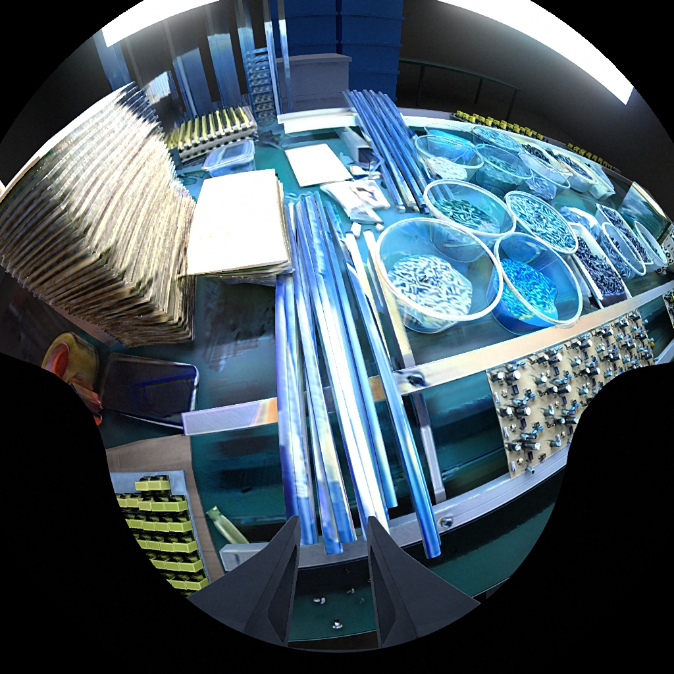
Query: Depth estimate for the flat white rectangular panel at column 307, row 158, please. Give it in metres.
Result: Around 0.506 m
Query: I want to know how far the plastic tube at column 359, row 293 is from the camera. Give it in metres.
Result: Around 0.265 m
Query: What distance separates the spot at column 420, row 380 from the camera (metres)?
Result: Around 0.214 m
Query: Work out how far the spot at column 601, row 348 is from the camera's viewpoint. Give it in metres.
Result: Around 0.219 m
Query: Give me the range from the camera to the spot at column 222, row 545. Give it in metres.
Result: Around 0.210 m
Query: How much distance separates the camera from the spot at column 293, row 629 (metres)?
Result: Around 0.163 m
